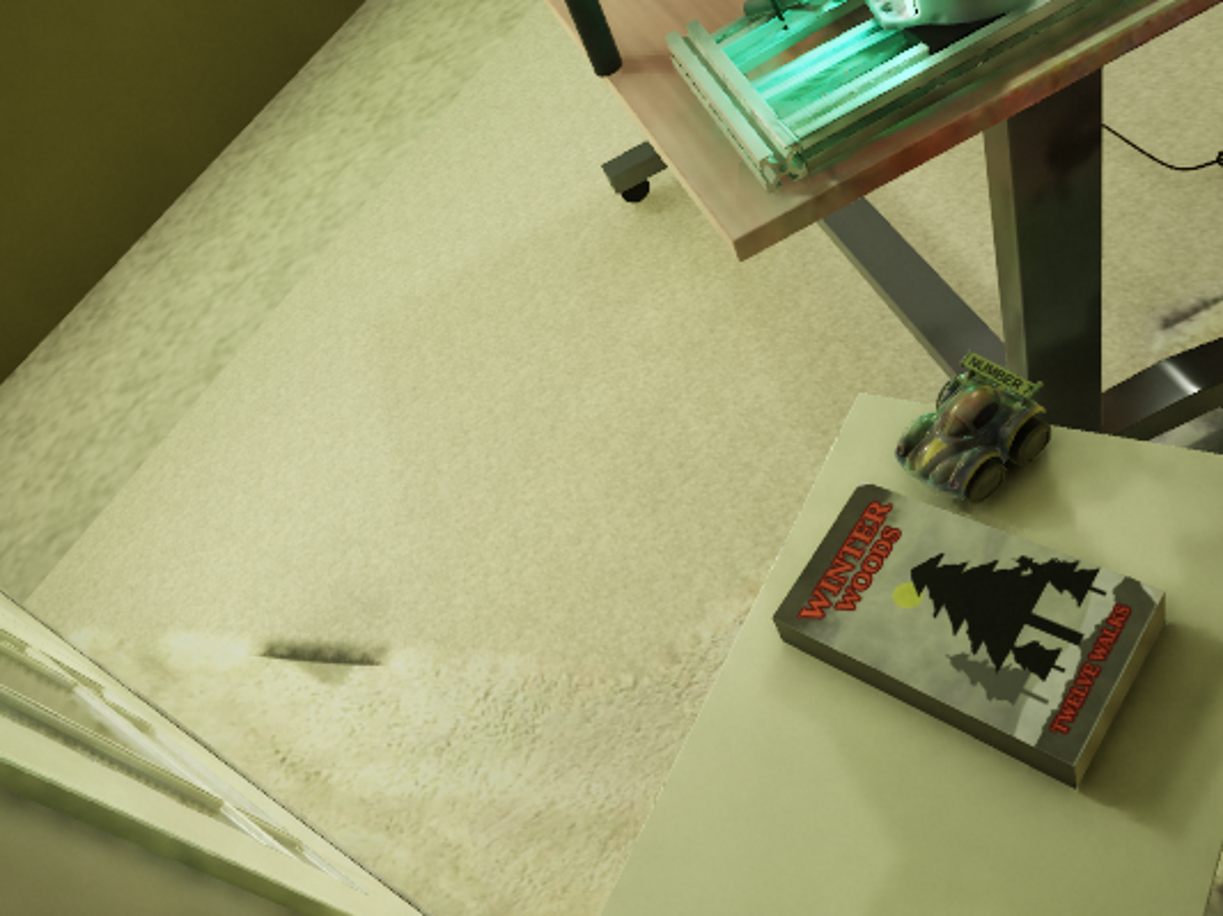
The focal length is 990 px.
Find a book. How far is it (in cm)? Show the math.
Position in the image: (1047, 664)
Edges: (922, 711), (1011, 535)
Span in pixels = sqrt((1011 - 922)**2 + (711 - 535)**2) = 197 px
Actual span ~ 10.9 cm
Depth = focal length * actual span / span in pixels = 990 * 10.9 / 197 = 54.8 cm
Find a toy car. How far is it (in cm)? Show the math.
Position in the image: (978, 430)
Edges: (930, 490), (1024, 378)
Span in pixels = sqrt((1024 - 930)**2 + (490 - 378)**2) = 146 px
Actual span ~ 8.4 cm
Depth = focal length * actual span / span in pixels = 990 * 8.4 / 146 = 57.0 cm
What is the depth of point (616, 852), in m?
1.33
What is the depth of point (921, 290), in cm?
152.9
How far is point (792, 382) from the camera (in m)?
1.69
